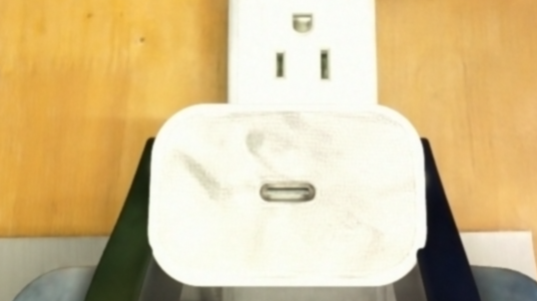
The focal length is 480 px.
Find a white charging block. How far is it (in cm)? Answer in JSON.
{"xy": [257, 168], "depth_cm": 7.3}
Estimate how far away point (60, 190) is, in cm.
15.8
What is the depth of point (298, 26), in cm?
14.1
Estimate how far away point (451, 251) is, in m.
0.071
